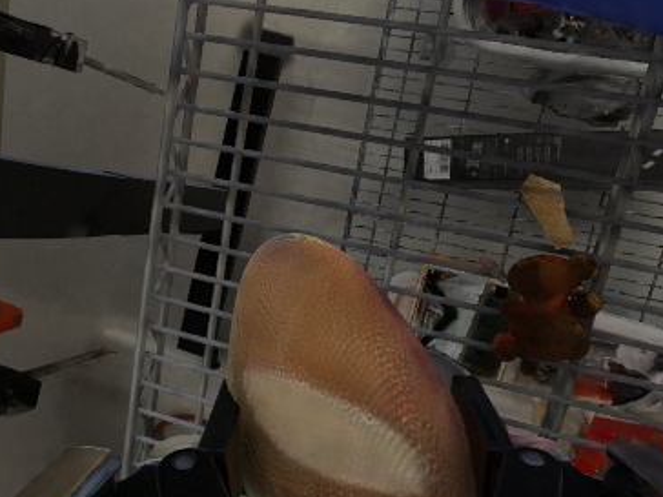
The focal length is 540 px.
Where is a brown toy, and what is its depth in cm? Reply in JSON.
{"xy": [541, 341], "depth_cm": 27.1}
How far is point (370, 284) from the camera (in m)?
0.140
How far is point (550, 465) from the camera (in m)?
0.110
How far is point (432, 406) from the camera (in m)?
0.129
